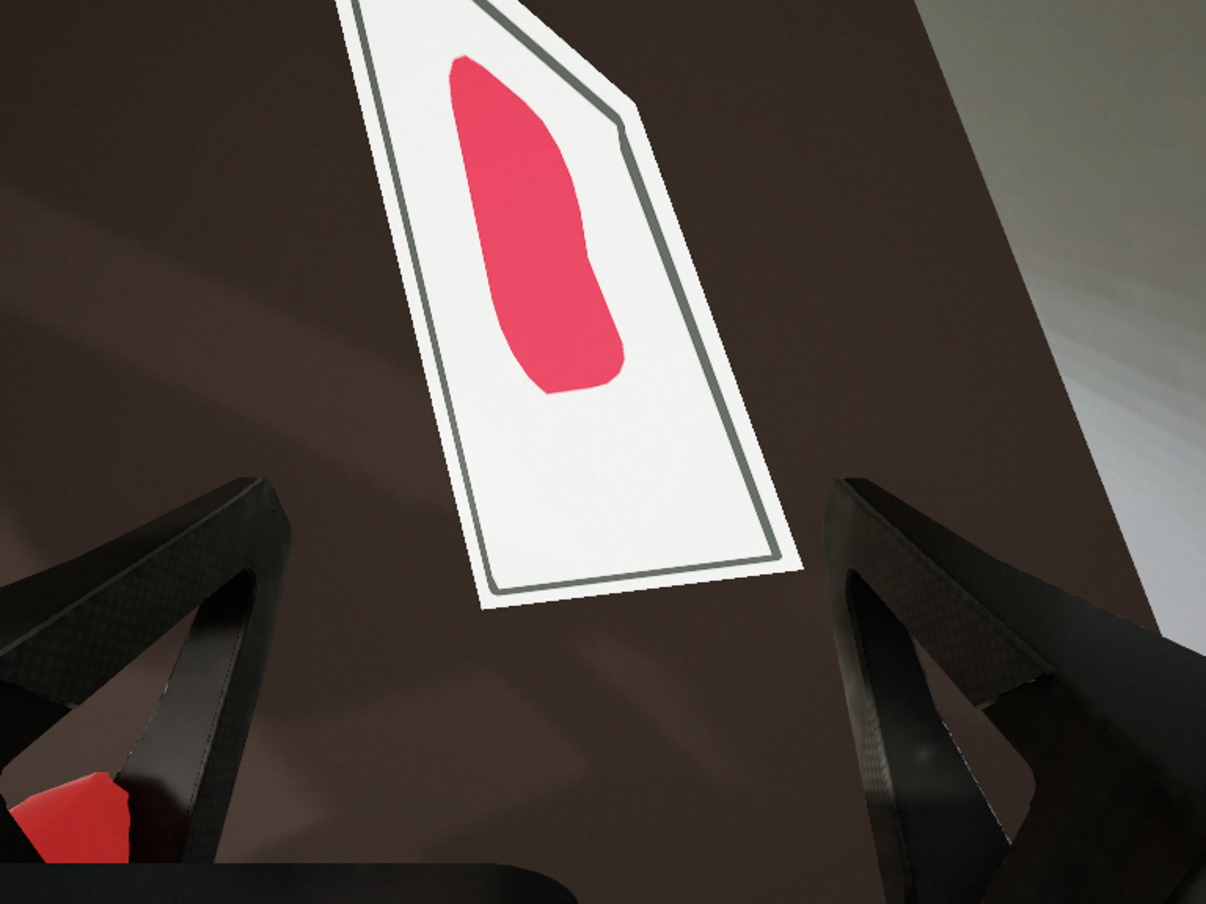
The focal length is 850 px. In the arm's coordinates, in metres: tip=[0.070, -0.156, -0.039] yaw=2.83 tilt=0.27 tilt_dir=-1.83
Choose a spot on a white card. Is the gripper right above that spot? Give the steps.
White card: at (597, 404)
Going straight down, the gripper lands at: (558, 491)
Error right in the picture ~ 0.006 m
Error up in the picture ~ 0.015 m
Picture right, in the arm's axes = (cos(yaw), sin(yaw)) = (cos(2.83), sin(2.83)) = (-0.952, 0.307)
Picture up, in the arm's axes = (-sin(yaw), cos(yaw)) = (-0.307, -0.952)
Move = error right * picture right + error up * picture up = 0.006 * (-0.952, 0.307) + 0.015 * (-0.307, -0.952) = (-0.010, -0.012) m
Goal = tip + move = (0.070, -0.156) + (-0.010, -0.012) = (0.060, -0.168) m
Length of the move = sqrt((-0.010)**2 + (-0.012)**2) = 0.016 m
Lined up (within 0.02 m)? 0.016 < 0.02, so yes
